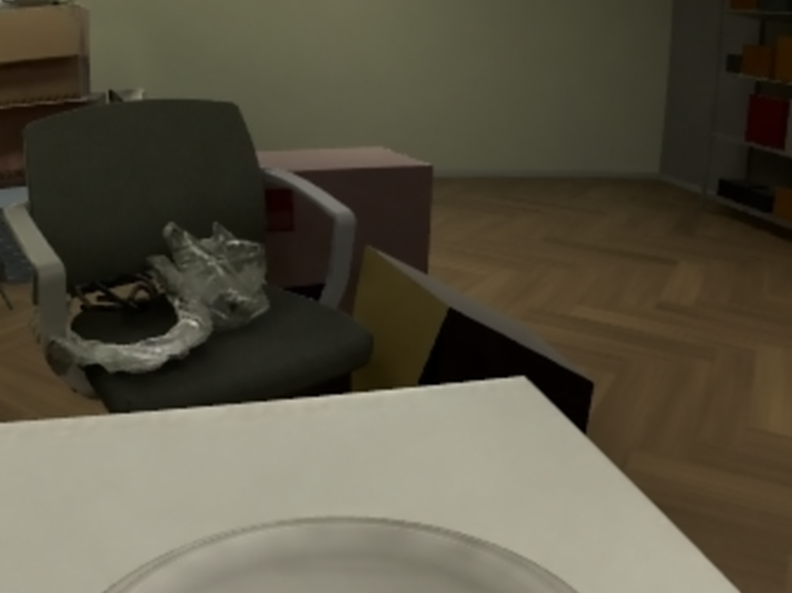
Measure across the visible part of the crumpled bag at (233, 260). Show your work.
Real size ≈ 15.7 cm
Opposite edges: (186, 284), (264, 245)
Apparent size = √((264 - 186)² + (284 - 245)²) = 87 px
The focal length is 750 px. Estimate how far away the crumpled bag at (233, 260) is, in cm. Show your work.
Distance from the camera = focal length × real size / apparent size = 750 × 15.7 / 87 = 135.3 cm
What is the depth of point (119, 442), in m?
0.369
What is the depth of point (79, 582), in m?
0.268
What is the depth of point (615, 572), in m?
0.277
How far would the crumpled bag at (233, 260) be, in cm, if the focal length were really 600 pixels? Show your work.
Distance from the camera = focal length × real size / apparent size = 600 × 15.7 / 87 = 108.3 cm
